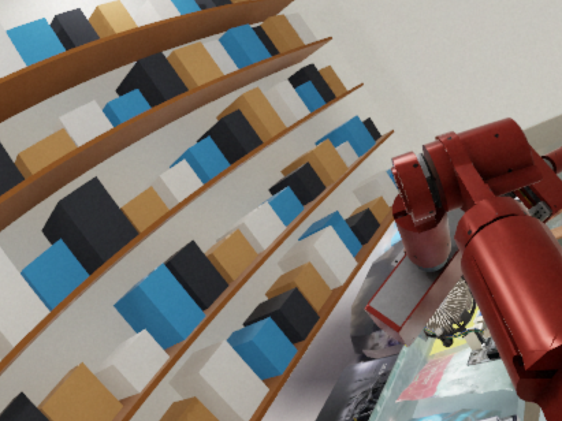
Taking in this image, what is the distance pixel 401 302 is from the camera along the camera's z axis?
44.2 cm

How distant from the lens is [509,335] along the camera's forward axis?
0.678 ft

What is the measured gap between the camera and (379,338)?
1123 mm

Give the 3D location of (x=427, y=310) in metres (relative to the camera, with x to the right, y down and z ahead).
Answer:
(0.149, 0.101, 0.468)

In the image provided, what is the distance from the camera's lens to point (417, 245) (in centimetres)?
38.7

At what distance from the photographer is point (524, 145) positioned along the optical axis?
30.5 centimetres

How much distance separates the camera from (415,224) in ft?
1.192

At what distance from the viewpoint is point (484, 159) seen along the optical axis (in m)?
0.311

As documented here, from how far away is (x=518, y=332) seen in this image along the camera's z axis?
0.200 metres

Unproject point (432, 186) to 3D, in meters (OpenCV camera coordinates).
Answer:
(0.105, -0.019, 0.329)

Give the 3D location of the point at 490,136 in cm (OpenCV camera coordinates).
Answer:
(14.2, -5.7, 31.5)

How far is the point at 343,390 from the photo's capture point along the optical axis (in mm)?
1055
